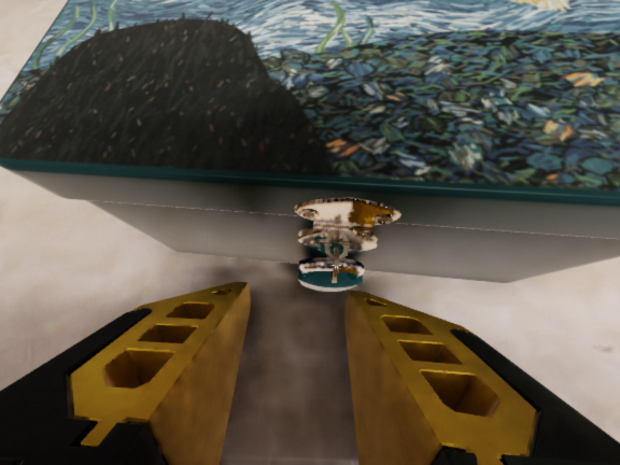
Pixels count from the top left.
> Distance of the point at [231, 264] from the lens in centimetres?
11.8 centimetres
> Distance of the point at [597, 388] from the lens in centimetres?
10.4 centimetres
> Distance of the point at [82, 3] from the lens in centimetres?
6.9 centimetres
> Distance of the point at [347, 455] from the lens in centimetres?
9.4 centimetres
